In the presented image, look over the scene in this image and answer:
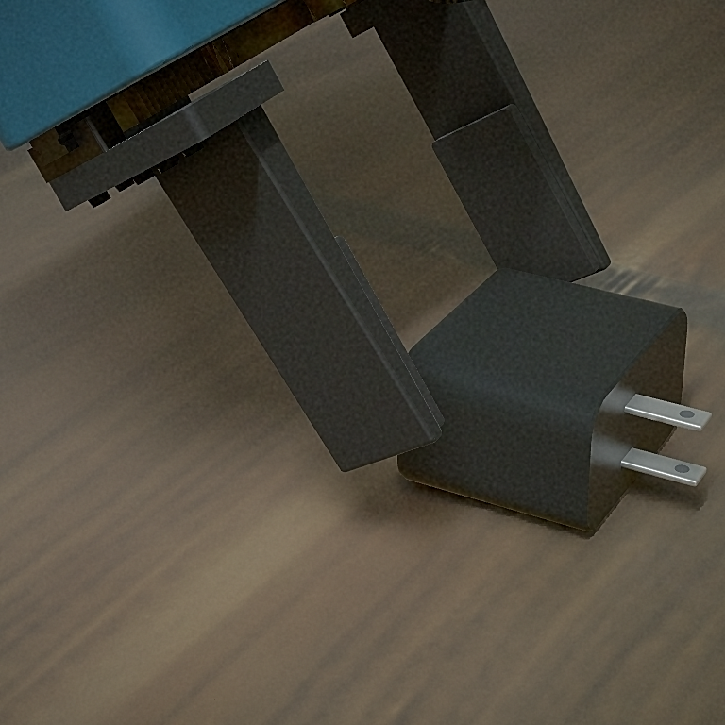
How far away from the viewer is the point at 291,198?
337 mm

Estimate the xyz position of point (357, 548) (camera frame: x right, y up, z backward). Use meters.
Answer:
(-0.001, -0.037, -0.371)

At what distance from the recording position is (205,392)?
0.426 m

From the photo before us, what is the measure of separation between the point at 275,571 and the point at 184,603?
0.020 meters

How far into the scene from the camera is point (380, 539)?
0.374m

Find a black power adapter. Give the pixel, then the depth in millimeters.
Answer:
(516,351), 376 millimeters

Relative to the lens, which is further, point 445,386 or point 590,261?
point 590,261

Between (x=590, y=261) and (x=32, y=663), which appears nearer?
(x=32, y=663)

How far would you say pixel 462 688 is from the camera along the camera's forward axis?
0.333 m

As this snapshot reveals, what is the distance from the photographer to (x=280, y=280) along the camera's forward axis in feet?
1.135

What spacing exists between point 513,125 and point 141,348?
0.105m

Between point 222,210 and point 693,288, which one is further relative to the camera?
point 693,288

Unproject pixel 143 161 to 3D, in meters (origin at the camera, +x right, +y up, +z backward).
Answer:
(-0.038, 0.034, -0.323)

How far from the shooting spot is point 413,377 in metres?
0.350

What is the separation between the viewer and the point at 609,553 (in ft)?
1.211

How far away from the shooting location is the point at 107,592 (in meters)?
0.359

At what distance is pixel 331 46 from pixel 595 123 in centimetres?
10.6

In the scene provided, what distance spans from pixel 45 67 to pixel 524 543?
5.22 inches
